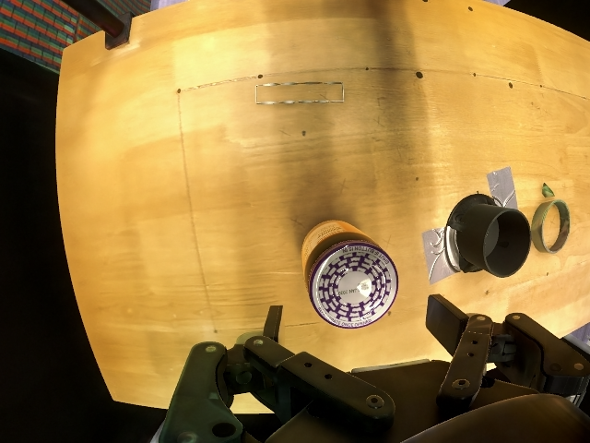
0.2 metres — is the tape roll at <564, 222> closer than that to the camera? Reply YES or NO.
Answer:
NO
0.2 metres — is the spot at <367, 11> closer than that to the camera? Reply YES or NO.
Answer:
NO
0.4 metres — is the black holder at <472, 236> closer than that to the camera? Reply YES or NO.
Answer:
YES
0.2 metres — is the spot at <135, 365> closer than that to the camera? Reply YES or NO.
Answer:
NO
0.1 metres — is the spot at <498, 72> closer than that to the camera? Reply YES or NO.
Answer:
NO
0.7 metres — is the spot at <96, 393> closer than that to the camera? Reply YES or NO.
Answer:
YES
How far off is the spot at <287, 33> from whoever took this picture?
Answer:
0.30 metres
